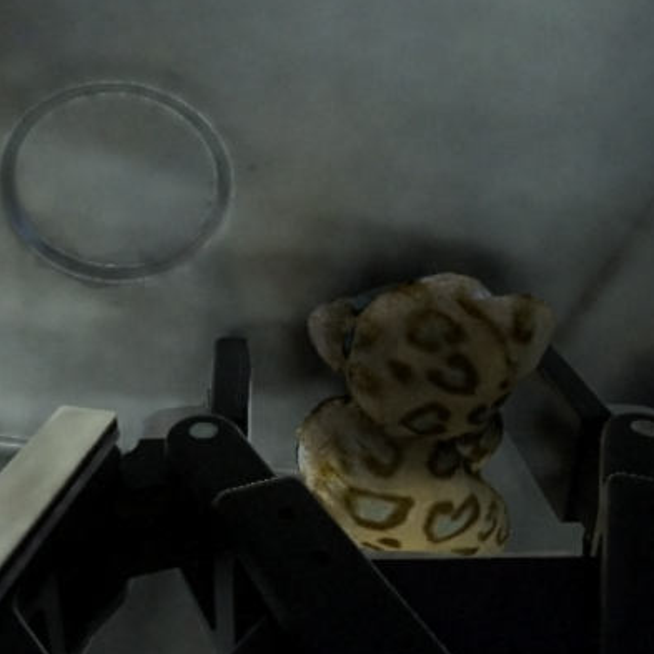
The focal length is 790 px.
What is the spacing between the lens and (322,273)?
16.1 centimetres

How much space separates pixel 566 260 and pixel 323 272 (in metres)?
0.05

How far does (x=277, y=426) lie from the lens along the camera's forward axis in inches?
7.46

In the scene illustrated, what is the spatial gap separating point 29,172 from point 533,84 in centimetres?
8.9

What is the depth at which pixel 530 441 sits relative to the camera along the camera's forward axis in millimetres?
161

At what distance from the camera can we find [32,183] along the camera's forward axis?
137mm

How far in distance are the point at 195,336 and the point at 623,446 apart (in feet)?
0.28

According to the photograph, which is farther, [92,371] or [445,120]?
[92,371]

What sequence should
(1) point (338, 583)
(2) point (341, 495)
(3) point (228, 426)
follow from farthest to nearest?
(2) point (341, 495)
(3) point (228, 426)
(1) point (338, 583)

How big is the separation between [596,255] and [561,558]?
8.6cm

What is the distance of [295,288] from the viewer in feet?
0.53

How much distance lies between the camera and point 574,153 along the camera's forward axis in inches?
6.03

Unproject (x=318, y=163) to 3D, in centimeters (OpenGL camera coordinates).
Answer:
(-0.2, 3.0, -14.4)

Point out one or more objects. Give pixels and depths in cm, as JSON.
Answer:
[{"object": "spotted beige plush", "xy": [416, 345], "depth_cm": 14.3}]

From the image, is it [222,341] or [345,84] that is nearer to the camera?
[345,84]

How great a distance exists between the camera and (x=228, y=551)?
10.1 centimetres

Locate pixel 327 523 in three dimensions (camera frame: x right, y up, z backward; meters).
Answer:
(0.000, -0.024, -0.096)

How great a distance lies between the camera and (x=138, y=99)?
0.13 meters
